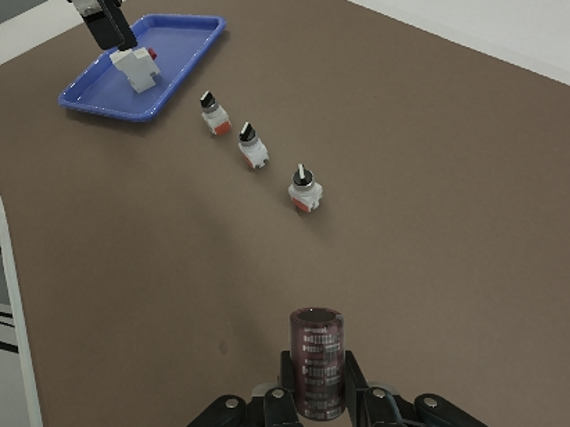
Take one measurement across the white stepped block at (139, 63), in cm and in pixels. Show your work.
Real span ~ 7.2 cm
Opposite edges: (125, 74), (155, 52)
Apparent span = sqrt((155 - 125)**2 + (74 - 52)**2) = 37 px
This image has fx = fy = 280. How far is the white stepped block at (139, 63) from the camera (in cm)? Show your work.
Depth = focal length * real span / apparent span = 280 * 7.2 / 37 = 54.5 cm
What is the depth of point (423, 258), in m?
0.324
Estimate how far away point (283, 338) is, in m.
0.305
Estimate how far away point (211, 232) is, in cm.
38.9
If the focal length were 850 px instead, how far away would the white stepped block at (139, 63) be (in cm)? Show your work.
Depth = focal length * real span / apparent span = 850 * 7.2 / 37 = 165.4 cm
